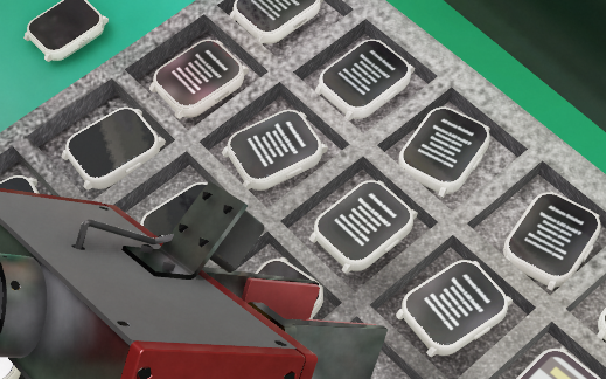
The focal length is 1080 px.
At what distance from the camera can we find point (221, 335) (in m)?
0.361

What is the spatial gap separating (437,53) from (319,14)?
8.2 centimetres

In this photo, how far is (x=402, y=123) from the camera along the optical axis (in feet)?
1.978

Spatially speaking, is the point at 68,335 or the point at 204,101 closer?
the point at 68,335

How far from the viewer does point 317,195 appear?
1.915 ft

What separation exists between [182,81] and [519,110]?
0.629 ft

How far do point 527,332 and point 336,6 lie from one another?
242mm

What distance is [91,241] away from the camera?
1.378 feet

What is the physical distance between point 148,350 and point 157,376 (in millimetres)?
10

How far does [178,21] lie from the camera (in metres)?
0.651

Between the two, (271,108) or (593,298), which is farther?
(271,108)

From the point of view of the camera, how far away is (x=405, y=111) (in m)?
0.607

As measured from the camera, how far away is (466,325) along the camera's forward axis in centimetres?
53.4

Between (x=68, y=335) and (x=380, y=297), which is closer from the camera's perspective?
(x=68, y=335)

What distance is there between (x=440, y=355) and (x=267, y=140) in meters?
0.155

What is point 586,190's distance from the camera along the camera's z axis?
0.574m

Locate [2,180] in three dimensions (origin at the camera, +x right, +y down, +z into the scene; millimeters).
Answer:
(-167, -5, 595)

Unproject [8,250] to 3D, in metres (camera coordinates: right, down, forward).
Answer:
(-0.111, 0.023, 0.403)

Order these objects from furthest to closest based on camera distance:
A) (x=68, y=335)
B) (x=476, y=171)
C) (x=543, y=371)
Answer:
(x=476, y=171)
(x=543, y=371)
(x=68, y=335)

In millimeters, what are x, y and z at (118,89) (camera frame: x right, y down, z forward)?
(-108, -59, 633)

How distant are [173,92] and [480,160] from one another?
0.178 m

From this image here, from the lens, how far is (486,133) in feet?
1.959

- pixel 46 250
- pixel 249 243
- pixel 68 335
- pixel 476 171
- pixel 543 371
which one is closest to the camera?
pixel 68 335
